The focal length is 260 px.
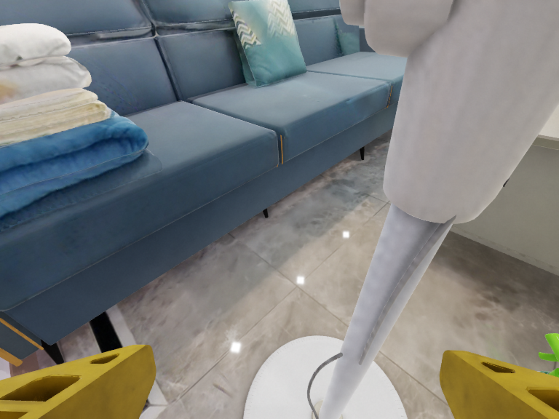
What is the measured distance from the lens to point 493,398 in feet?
0.201

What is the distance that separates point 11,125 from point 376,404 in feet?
2.985

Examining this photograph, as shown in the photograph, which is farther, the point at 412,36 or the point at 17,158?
the point at 17,158

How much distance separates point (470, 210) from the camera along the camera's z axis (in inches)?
5.21

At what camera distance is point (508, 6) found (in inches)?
3.30

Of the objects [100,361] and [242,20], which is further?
[242,20]

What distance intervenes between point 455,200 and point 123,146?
2.092ft

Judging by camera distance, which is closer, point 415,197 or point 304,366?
point 415,197

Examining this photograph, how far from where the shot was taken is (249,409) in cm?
56.4

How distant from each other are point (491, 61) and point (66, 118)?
0.669 metres

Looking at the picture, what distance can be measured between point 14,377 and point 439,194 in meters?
0.168

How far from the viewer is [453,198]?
0.127 metres

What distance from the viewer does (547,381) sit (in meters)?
0.060

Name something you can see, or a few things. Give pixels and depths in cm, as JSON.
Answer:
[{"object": "folded blue blanket", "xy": [53, 170], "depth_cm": 50.8}, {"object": "teal cushion", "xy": [266, 60], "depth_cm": 130.3}, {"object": "folded white quilt", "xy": [29, 72], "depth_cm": 46.3}]

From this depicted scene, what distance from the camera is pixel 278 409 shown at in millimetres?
557

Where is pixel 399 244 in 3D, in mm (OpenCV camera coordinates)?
(81, 23, 172)

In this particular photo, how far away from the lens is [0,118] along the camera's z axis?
45.8 cm

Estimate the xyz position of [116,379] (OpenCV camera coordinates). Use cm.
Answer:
(-4.5, 4.7, 7.0)
